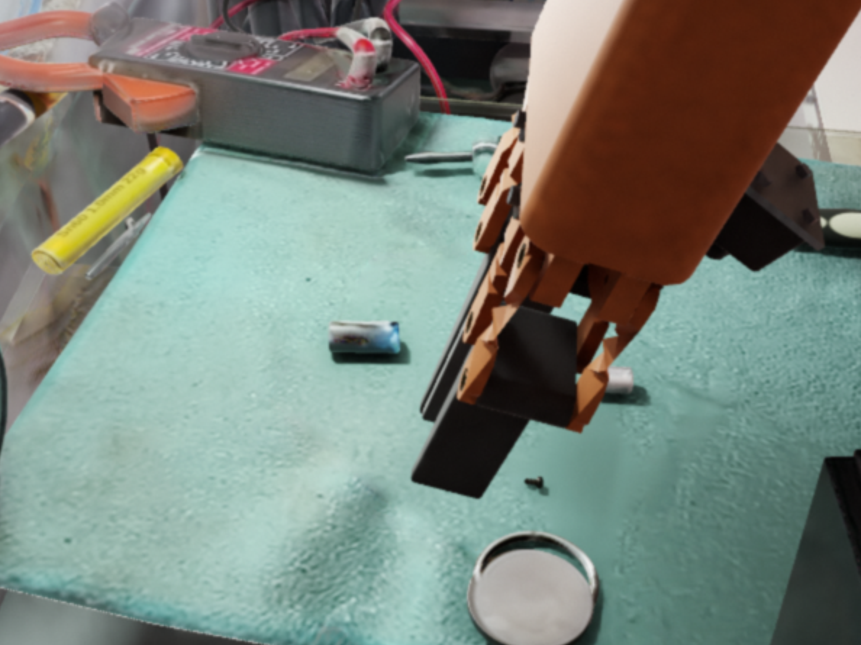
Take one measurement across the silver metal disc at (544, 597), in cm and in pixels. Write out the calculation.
Physical size ≈ 3.9 cm
Endpoints: (471, 577), (592, 610)
Apparent size = √((592 - 471)² + (610 - 577)²) = 125 px
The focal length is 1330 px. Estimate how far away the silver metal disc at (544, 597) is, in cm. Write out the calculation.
Depth = focal length · physical size / apparent size = 1330 · 3.9 / 125 = 41.5 cm
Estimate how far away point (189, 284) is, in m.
0.54
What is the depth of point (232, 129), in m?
0.61
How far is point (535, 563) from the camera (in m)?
0.42
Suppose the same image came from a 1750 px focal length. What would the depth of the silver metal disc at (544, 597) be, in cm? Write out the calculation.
Depth = focal length · physical size / apparent size = 1750 · 3.9 / 125 = 54.6 cm
